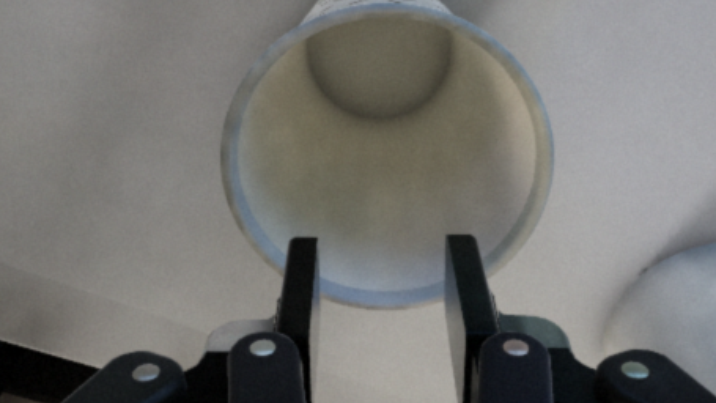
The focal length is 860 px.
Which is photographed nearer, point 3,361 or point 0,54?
point 0,54

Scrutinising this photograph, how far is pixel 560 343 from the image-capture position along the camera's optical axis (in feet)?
0.499

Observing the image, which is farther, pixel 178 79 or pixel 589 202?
pixel 589 202

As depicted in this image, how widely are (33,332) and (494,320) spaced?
0.979ft

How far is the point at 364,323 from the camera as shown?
38.9cm

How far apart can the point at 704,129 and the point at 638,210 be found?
0.042 m

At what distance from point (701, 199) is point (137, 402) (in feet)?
0.950

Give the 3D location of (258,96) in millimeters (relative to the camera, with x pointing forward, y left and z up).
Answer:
(245, 28, 30)

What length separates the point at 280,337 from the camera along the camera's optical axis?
146 mm

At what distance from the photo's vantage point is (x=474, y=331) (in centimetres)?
15.1

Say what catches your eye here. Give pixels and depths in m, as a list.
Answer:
- white patterned paper cup (354, 87): 0.329 m

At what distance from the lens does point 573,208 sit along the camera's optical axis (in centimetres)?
36.1

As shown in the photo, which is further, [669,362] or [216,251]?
[216,251]

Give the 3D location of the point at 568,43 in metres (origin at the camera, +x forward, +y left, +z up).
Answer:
(0.328, -0.081, 0.061)

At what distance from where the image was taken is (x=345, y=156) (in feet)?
1.008

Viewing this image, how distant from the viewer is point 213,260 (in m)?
0.375

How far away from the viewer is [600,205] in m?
0.360

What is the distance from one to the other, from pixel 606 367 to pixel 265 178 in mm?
140
